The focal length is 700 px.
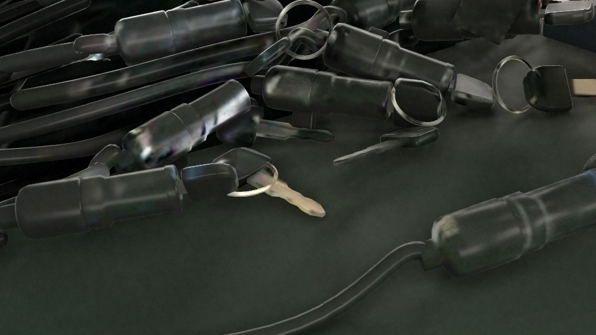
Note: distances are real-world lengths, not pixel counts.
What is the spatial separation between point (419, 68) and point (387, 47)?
0.016 metres

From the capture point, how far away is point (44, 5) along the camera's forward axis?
336 mm

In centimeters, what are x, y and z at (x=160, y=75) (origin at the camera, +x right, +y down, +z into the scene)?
(-6.0, -4.0, 30.6)

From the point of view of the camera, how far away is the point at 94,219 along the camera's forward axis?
24.7 cm

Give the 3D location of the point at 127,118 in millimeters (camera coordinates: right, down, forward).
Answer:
(-75, -21, 305)

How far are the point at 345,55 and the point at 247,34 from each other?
7.1 cm

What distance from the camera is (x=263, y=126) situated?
308 millimetres

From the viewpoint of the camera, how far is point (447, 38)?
0.323 m

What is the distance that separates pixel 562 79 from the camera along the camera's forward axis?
0.302 meters

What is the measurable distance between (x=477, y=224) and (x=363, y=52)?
11.8 centimetres

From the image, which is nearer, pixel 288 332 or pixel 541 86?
pixel 288 332

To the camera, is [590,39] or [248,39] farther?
[590,39]

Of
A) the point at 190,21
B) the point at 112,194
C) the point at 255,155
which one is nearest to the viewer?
the point at 112,194

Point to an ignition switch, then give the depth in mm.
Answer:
(53, 216), 244 mm

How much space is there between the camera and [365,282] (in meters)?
0.211

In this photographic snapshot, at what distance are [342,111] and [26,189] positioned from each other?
13.1cm

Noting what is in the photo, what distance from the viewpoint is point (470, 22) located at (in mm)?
306

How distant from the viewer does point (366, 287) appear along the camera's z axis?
21.1 centimetres
